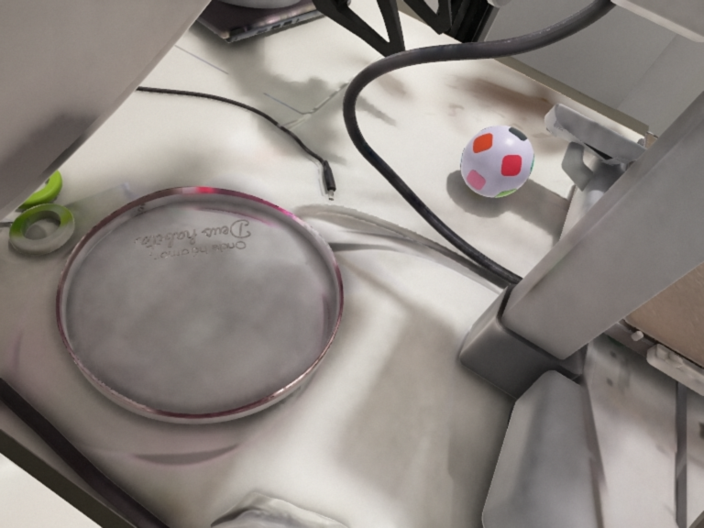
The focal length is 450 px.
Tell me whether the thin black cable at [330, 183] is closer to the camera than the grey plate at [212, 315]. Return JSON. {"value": false}
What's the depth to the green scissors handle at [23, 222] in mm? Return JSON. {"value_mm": 296}
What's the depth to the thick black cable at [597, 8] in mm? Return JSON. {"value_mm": 230}
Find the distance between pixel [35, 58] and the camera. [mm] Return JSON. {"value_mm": 85}
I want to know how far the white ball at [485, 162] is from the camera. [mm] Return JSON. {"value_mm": 404}
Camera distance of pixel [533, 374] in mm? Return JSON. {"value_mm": 290}
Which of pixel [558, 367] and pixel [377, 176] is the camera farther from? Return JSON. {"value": "pixel [377, 176]"}
